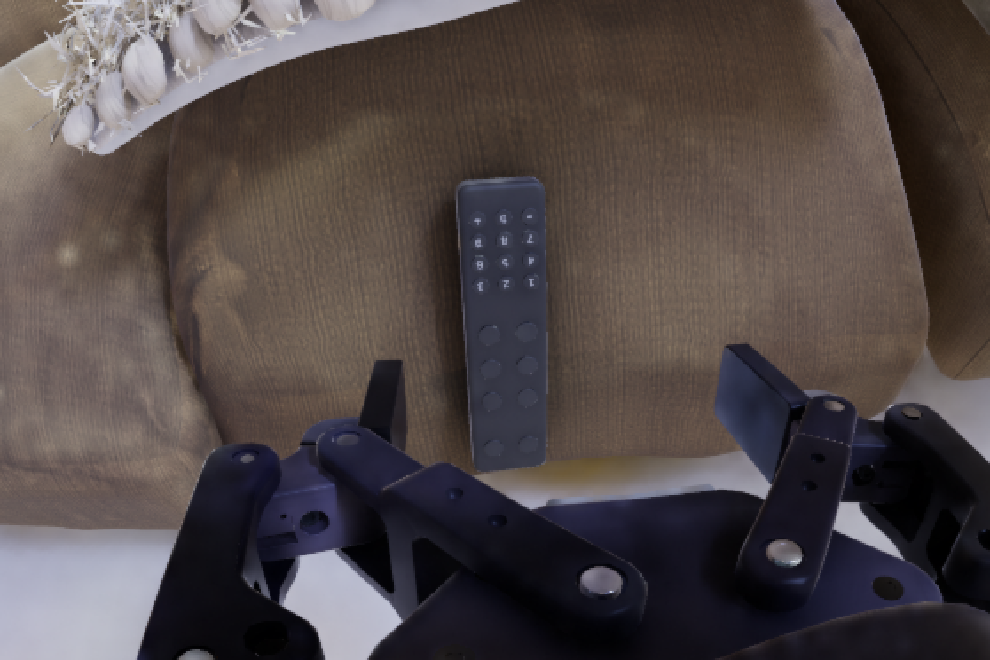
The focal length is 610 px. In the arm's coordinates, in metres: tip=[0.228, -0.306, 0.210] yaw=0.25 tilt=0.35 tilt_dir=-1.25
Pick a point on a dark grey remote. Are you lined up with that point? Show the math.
Dark grey remote: pixel (494, 329)
Spot straight below the gripper: (494, 121)
Offset right in the picture ~ -0.005 m
Offset up in the picture ~ -0.091 m
Picture right, in the arm's axes = (cos(yaw), sin(yaw)) = (cos(0.25), sin(0.25)) = (0.969, 0.247)
Picture up, in the arm's axes = (-sin(yaw), cos(yaw)) = (-0.247, 0.969)
Move = offset right * picture right + offset up * picture up = -0.005 * (0.969, 0.247) + (-0.091) * (-0.247, 0.969) = (0.018, -0.089) m
Target = tip + move = (0.228, -0.306) + (0.018, -0.089) = (0.246, -0.395) m
Length of the move = sqrt(0.018**2 + (-0.089)**2) = 0.091 m
Lined up (within 0.02 m)? 0.091 >= 0.02, so no
